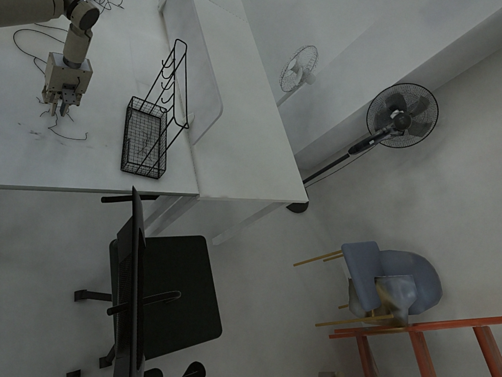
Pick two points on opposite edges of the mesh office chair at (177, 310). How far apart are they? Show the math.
Real size: about 49.7 cm
Edges: (110, 273), (220, 334)
Apparent size = sqrt((220 - 110)^2 + (334 - 273)^2) = 126 px
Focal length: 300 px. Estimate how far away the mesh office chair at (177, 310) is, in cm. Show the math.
Distance from the camera = focal length * real size / apparent size = 300 * 49.7 / 126 = 118.3 cm
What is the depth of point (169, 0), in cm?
126.0
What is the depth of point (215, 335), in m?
1.191
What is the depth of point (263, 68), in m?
1.682
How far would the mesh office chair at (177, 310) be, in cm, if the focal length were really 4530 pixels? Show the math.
Distance from the camera = focal length * real size / apparent size = 4530 * 49.7 / 126 = 1786.8 cm
